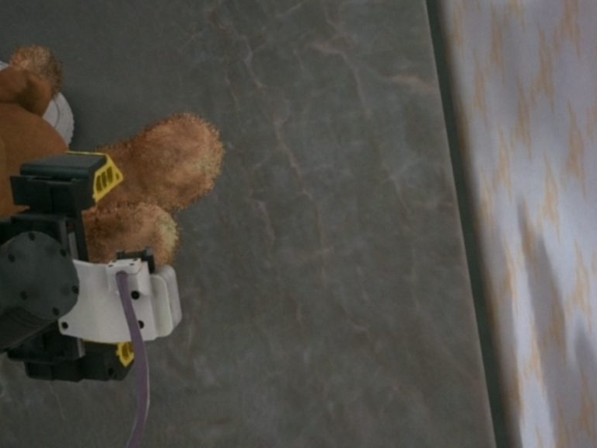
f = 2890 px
What's the camera's distance to the spot at (396, 1)?
[A] 15.4 ft [B] 7.5 ft [C] 31.3 ft
[B] 7.5 ft

What's the camera's distance to the spot at (521, 386)?
[A] 7.2 ft [B] 12.8 ft [C] 4.0 ft
[A] 7.2 ft

What's the camera's distance to the spot at (281, 197)?
[A] 16.0 ft [B] 34.5 ft [C] 74.6 ft [D] 7.4 ft
[D] 7.4 ft

